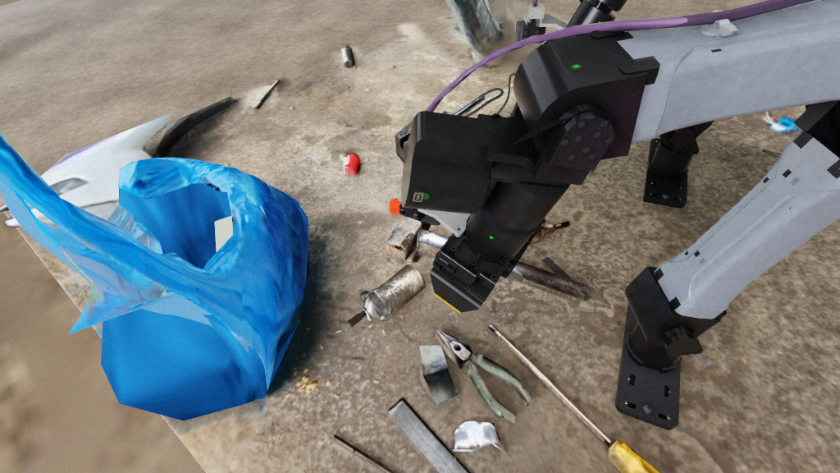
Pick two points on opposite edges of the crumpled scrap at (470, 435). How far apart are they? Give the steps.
Real size ≈ 5.6 cm
Edge pixels: (454, 435), (499, 437)
Size in the image = sqrt((499 - 454)^2 + (437 - 435)^2) = 45 px
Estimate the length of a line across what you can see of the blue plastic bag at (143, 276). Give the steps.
Real size ≈ 31.3 cm
Edge pixels: (124, 404), (161, 157)
Size in the image = sqrt((161 - 124)^2 + (404 - 157)^2) = 250 px
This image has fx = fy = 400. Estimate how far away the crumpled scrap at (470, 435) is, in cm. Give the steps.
Distance from the camera = focal length * real size / size in the image = 400 * 5.6 / 45 = 49.8 cm
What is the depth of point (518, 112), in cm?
31.9
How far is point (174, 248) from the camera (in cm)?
63.7
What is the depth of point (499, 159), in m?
0.280
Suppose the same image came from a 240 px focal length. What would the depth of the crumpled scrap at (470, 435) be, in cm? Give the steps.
Distance from the camera = focal length * real size / size in the image = 240 * 5.6 / 45 = 29.9 cm
